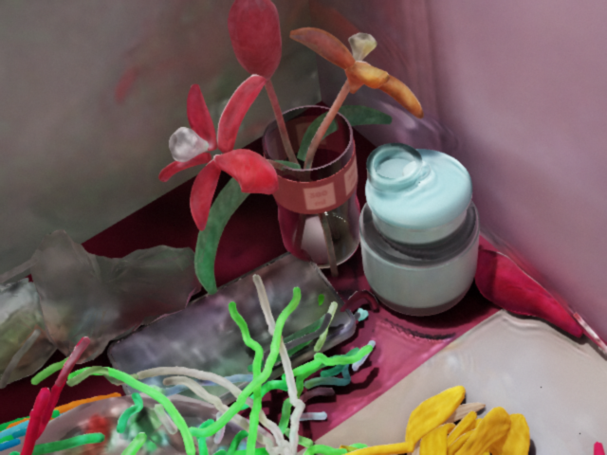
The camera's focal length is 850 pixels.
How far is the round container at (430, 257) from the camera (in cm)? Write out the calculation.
Actual span ≈ 7.7 cm
Endpoints: (362, 259), (477, 257)
Apparent span = √((477 - 362)² + (259 - 257)²) = 115 px
Depth = focal length · actual span / apparent span = 850 · 7.7 / 115 = 56.9 cm
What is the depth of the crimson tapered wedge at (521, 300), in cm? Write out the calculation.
Actual span ≈ 2.6 cm
Endpoints: (512, 312), (538, 283)
Apparent span = √((538 - 512)² + (312 - 283)²) = 39 px
Depth = focal length · actual span / apparent span = 850 · 2.6 / 39 = 56.7 cm
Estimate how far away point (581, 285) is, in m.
0.558
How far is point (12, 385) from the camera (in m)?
0.601
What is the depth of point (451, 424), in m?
0.528
